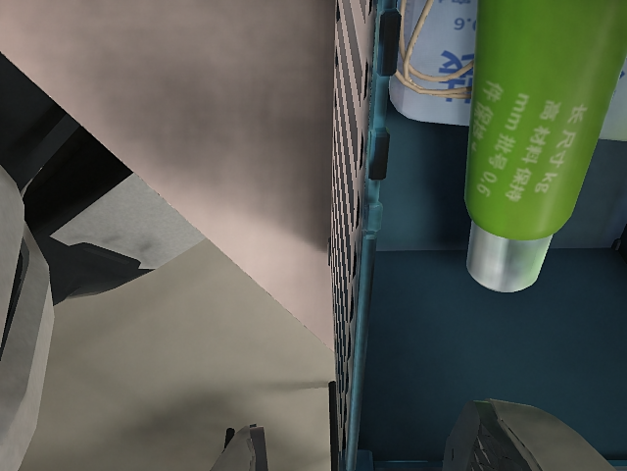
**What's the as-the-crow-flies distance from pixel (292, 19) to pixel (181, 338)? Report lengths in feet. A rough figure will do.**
4

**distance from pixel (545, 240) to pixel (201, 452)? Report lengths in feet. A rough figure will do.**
6

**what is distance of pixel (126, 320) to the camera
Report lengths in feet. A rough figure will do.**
4

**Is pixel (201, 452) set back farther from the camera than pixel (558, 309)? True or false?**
true

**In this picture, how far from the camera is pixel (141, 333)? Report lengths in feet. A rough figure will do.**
4

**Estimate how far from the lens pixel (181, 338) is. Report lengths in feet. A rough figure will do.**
4

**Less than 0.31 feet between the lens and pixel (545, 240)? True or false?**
false

